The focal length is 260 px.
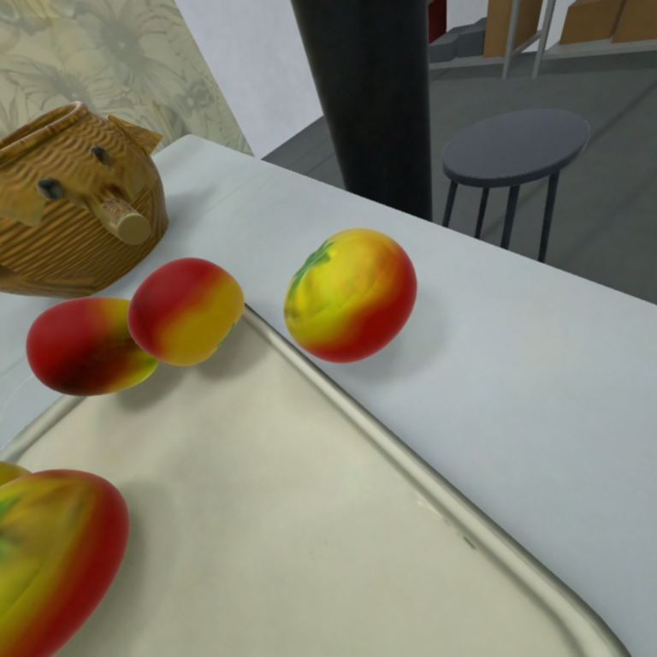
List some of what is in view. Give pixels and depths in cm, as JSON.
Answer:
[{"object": "red yellow tomato", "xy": [98, 336], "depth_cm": 15.7}, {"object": "stool", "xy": [538, 131], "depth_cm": 65.9}]

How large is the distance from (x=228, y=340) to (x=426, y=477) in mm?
155

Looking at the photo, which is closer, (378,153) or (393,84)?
(393,84)

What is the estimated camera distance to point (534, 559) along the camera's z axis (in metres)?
0.081

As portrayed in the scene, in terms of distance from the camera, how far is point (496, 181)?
24.62 inches

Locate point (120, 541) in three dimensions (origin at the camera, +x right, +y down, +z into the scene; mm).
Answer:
(-97, 99, 122)

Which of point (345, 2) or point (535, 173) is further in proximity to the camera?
point (535, 173)

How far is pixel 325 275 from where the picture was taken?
10.9cm

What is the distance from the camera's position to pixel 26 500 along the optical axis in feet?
0.356

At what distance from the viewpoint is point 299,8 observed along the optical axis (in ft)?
0.817

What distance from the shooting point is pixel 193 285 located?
0.146 m

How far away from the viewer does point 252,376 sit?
0.170 metres

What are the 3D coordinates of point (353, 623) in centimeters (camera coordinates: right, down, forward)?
(0.9, 10.5, 9.4)

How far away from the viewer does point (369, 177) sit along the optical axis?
1.144 feet

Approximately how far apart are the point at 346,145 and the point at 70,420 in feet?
1.295

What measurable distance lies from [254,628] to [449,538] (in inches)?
3.27

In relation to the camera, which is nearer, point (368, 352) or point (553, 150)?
point (368, 352)

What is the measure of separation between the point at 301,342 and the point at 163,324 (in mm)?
77
